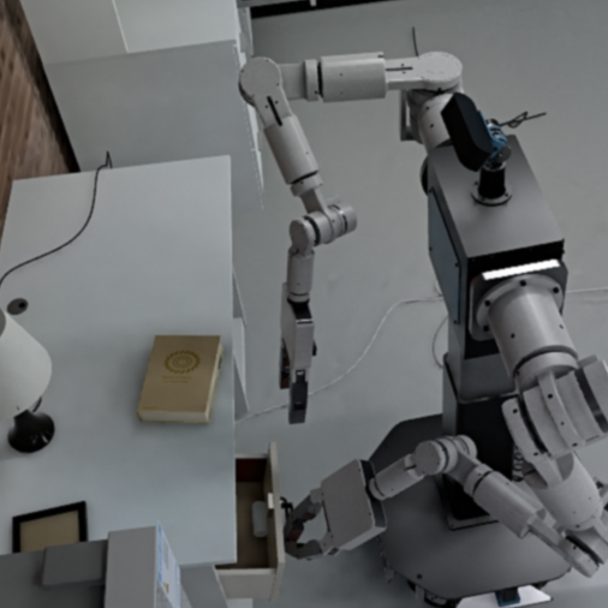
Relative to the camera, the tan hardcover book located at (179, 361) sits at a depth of 7 ft.
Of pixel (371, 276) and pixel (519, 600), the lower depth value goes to pixel (519, 600).
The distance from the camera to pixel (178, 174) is 9 ft.
